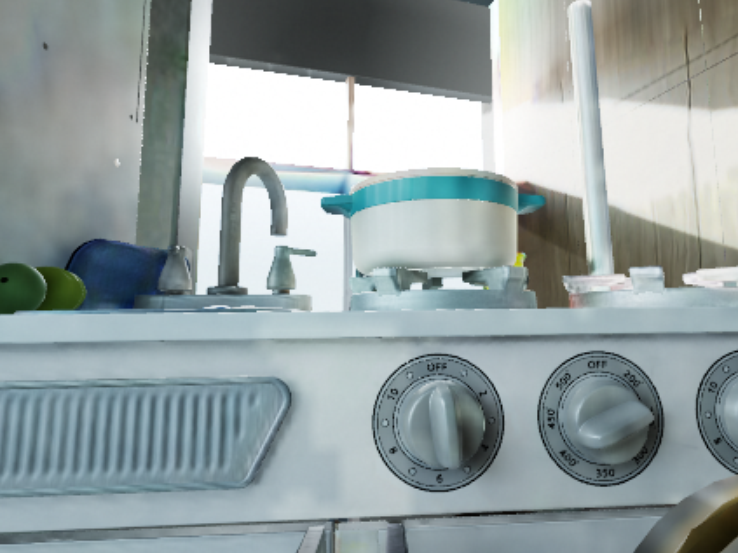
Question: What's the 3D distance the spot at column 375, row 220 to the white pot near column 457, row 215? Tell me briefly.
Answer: roughly 5.3 cm

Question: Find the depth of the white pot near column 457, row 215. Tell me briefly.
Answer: About 26.2 cm.

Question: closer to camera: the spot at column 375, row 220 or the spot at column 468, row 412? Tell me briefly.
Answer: That's the spot at column 468, row 412.

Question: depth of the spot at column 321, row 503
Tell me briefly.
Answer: 19.4 cm, roughly.

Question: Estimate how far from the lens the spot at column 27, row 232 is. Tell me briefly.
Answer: 34.4 cm or so.

